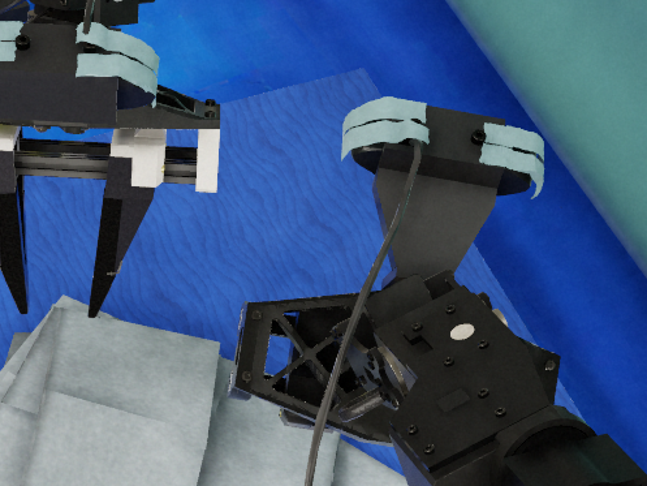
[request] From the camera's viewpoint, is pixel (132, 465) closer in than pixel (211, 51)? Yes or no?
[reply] yes
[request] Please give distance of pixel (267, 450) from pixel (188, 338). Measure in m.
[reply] around 0.07 metres
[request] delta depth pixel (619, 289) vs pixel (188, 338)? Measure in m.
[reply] around 0.22 metres
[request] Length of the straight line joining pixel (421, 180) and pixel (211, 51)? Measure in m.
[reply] around 0.49 metres
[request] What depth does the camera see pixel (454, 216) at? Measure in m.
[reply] around 1.15 metres
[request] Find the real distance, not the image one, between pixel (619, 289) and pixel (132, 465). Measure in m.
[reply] around 0.40 metres
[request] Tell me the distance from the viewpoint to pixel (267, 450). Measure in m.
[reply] around 1.31 metres
